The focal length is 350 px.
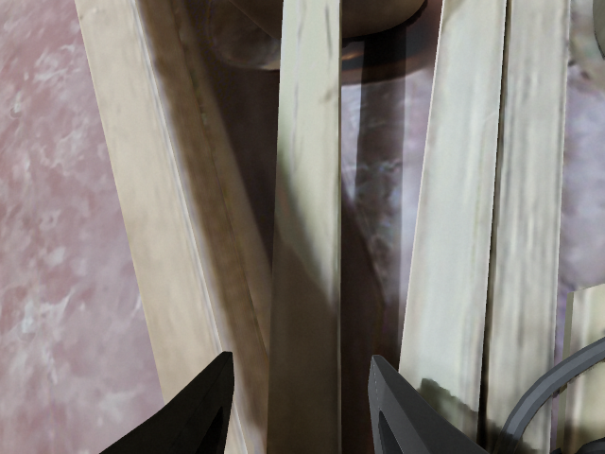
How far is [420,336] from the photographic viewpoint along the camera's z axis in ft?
0.48

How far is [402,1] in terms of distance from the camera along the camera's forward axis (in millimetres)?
193

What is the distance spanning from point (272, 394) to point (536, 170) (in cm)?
15.5

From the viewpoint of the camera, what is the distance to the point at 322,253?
0.13 metres

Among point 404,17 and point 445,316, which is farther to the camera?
point 404,17

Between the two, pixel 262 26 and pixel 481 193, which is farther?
pixel 262 26

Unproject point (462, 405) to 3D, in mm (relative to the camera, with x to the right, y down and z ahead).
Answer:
(63, 70, 136)

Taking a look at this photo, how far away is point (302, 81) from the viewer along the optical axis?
0.469ft

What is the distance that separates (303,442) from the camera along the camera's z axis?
0.407 feet

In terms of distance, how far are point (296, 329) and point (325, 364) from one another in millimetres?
16

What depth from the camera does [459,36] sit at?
0.17 metres

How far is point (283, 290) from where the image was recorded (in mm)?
134

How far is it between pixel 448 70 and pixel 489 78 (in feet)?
0.06

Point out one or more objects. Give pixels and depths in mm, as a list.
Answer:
- grey drill cord [528, 401]: 138 mm
- light wooden slat [315, 273]: 131 mm

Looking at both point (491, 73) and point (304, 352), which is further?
point (491, 73)

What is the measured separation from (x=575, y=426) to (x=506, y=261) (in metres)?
0.07

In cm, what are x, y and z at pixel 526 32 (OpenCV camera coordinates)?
(11.6, -10.1, 18.0)

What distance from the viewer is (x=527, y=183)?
163mm
